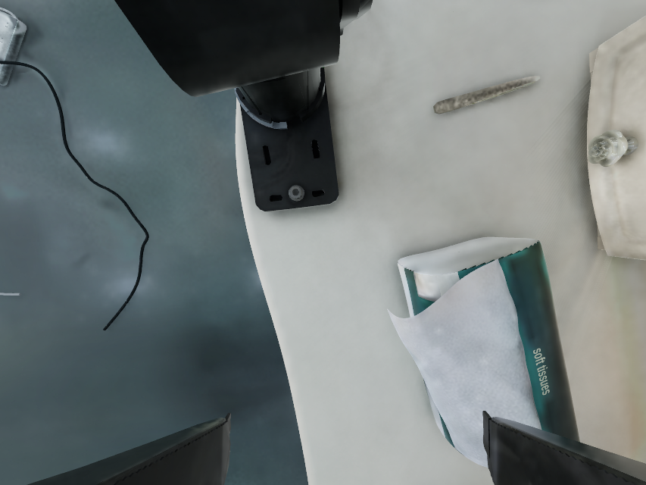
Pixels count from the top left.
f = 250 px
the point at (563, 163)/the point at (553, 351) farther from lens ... point at (563, 163)
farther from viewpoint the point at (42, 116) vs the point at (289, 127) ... point at (42, 116)
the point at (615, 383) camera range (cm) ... 23.2
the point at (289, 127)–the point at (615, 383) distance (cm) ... 39.3
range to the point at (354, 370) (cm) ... 23.6
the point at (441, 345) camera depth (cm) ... 15.2
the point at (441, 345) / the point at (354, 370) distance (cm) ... 11.0
